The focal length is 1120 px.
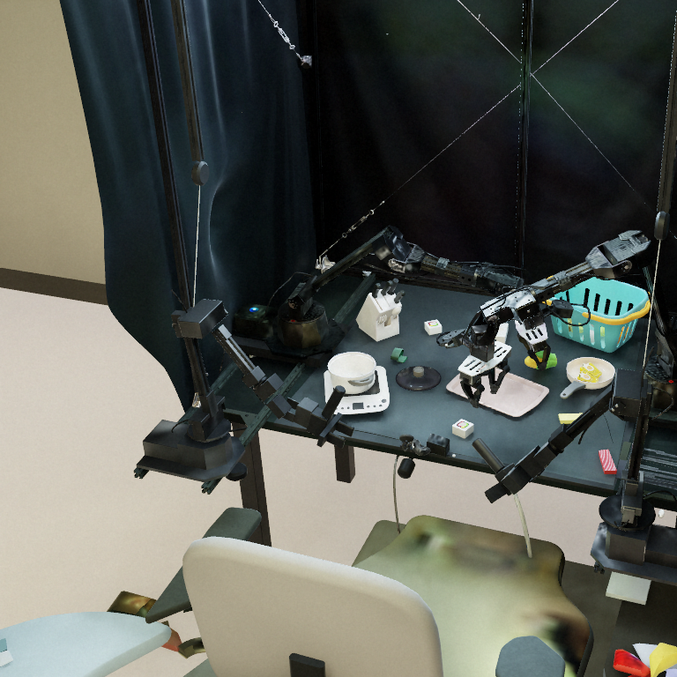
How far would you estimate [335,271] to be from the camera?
281.0 centimetres

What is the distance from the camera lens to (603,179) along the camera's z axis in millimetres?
2883

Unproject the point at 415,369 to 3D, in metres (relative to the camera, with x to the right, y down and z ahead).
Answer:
(0.194, 0.079, 2.807)

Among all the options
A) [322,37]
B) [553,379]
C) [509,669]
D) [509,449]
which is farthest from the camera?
[322,37]

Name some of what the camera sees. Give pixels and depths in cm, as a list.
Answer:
- white pot (356, 369): 279.9 cm
- white utensil block (366, 319): 299.6 cm
- toy frying pan (610, 373): 277.4 cm
- pot lid (416, 379): 279.7 cm

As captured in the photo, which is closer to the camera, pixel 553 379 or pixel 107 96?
pixel 107 96

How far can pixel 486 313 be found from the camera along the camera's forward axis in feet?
7.912

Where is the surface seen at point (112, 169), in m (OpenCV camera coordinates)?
(-0.469, -0.350, 2.319)

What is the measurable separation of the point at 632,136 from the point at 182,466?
1.376 metres

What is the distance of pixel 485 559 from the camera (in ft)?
8.424

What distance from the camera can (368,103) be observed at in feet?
9.950

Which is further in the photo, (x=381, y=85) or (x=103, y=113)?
(x=381, y=85)

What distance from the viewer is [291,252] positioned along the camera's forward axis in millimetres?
3129

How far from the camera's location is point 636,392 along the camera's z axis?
2.011 m

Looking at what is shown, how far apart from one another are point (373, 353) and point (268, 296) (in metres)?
0.358

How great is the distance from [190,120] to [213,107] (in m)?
0.411

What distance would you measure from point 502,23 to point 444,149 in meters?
0.373

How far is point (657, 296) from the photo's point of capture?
96.52 inches
